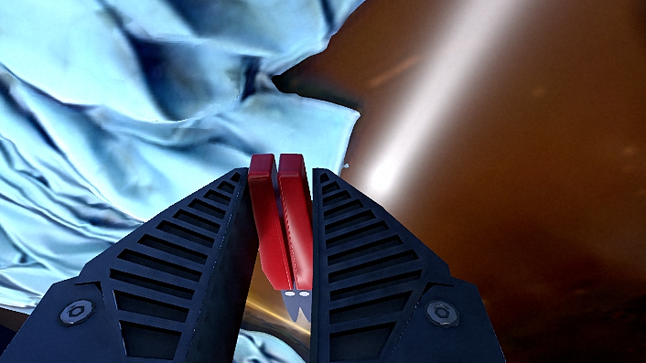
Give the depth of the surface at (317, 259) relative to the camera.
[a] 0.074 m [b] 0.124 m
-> [a]
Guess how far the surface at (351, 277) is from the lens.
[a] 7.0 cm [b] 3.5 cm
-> [a]
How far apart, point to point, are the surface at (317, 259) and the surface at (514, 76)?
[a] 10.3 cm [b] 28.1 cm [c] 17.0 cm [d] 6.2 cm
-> [c]
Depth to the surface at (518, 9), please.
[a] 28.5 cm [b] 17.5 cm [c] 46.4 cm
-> [b]
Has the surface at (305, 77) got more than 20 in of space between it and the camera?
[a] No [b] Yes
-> [a]
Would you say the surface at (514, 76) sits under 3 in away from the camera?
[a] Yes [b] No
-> [b]
